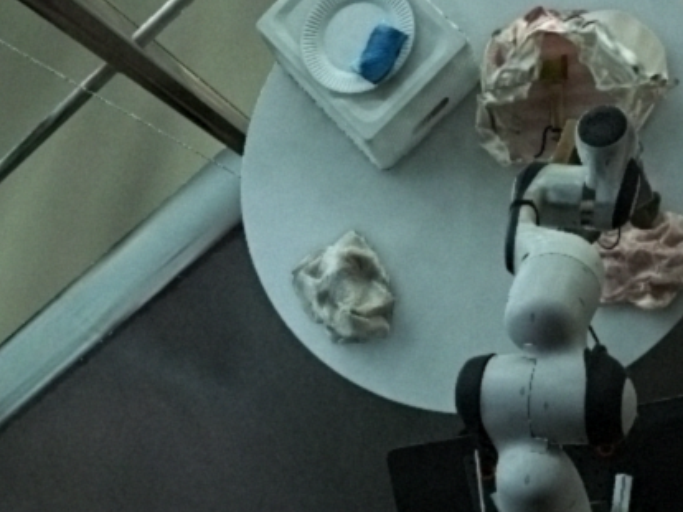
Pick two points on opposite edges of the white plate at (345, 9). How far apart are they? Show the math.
Real size ≈ 22.2 cm
Edge pixels: (301, 35), (413, 35)
Size in the image = 413 - 301 = 112 px
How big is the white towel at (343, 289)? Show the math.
Real size ≈ 21.8 cm
Edge pixels: (322, 247), (368, 335)
Size in the image = √((368 - 322)² + (335 - 247)²) = 99 px
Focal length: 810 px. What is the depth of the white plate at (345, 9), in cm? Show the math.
Distance from the camera = focal length × real size / size in the image = 810 × 22.2 / 112 = 160.6 cm
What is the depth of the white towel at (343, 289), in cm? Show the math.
Distance from the camera = focal length × real size / size in the image = 810 × 21.8 / 99 = 178.4 cm
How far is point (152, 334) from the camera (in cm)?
267.2
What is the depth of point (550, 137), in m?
1.61
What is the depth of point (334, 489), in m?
2.46
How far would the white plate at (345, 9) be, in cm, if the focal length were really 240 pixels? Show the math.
Distance from the camera = focal length × real size / size in the image = 240 × 22.2 / 112 = 47.6 cm
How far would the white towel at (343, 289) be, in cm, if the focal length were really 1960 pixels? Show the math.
Distance from the camera = focal length × real size / size in the image = 1960 × 21.8 / 99 = 431.6 cm
